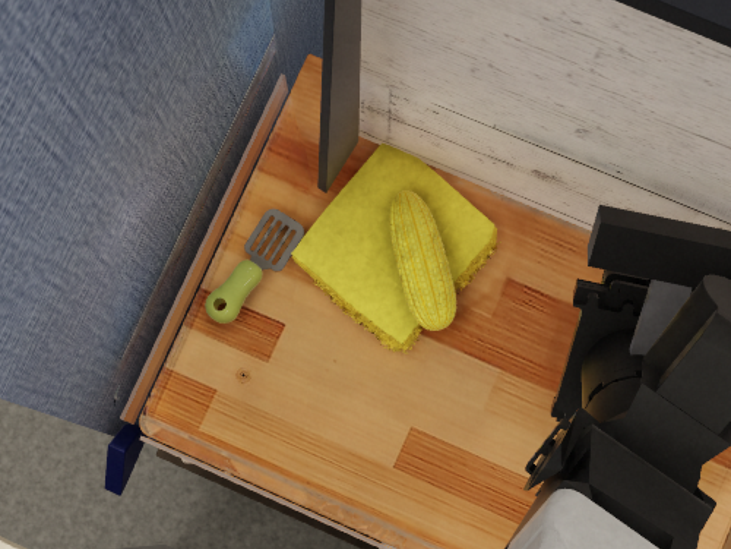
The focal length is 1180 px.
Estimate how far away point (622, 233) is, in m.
0.606
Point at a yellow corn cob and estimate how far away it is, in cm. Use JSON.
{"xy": [405, 221], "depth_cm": 79.5}
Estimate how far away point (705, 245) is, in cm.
60.2
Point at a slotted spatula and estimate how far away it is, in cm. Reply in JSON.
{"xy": [253, 268], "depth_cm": 81.3}
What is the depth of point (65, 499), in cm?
172.8
